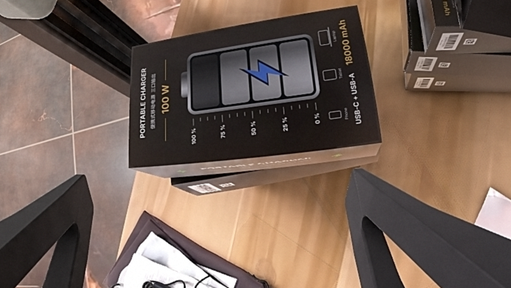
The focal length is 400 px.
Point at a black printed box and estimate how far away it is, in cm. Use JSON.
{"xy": [253, 108], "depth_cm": 27.0}
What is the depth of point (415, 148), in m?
0.45
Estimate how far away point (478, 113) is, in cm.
42.8
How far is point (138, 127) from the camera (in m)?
0.29
